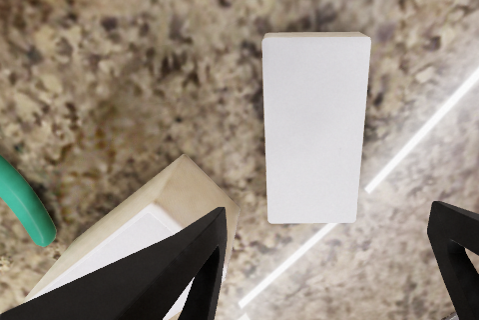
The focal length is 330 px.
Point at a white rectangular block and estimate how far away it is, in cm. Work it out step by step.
Pixel: (315, 159)
Opposite edges: (264, 127), (363, 127)
Size in the image = 363 − 264 = 99 px
True size ≈ 4.9 cm
Depth = focal length × true size ÷ size in the image = 330 × 4.9 ÷ 99 = 16.3 cm
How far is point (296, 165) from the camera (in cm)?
17.4
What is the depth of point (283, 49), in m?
0.152
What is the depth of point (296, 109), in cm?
16.2
